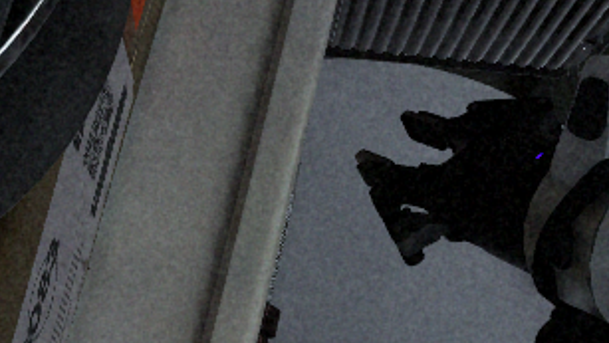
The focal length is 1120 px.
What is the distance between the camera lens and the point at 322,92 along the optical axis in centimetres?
140.2

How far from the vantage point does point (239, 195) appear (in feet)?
1.731

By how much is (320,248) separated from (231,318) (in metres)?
0.848

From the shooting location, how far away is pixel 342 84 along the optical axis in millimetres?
1406

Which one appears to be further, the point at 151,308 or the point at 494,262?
the point at 494,262

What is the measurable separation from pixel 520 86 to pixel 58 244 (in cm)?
182.8

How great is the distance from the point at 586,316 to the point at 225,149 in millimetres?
208

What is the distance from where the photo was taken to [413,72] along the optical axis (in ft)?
4.646

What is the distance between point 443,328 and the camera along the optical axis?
4.364 ft

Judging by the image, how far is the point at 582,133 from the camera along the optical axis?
0.540 meters

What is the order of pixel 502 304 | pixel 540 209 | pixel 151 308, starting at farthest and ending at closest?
pixel 502 304
pixel 540 209
pixel 151 308

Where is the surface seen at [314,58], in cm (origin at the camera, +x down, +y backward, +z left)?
(-5.4, -53.8, -0.5)

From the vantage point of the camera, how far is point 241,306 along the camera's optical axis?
50.4 centimetres

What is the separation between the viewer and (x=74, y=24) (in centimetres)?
29.5

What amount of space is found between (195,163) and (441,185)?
169 mm

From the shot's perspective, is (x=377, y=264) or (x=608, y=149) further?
(x=377, y=264)

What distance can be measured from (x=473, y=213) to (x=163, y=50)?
0.185 metres

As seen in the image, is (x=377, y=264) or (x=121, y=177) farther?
(x=377, y=264)

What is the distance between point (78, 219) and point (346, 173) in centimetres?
93.8

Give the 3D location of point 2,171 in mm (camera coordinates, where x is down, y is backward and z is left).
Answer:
(0, -312, 83)

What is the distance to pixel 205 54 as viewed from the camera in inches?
21.59

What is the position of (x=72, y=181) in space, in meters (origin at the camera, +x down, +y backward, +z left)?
(0.004, -0.419, 0.086)

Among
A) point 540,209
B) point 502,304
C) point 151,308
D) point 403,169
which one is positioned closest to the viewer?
point 151,308
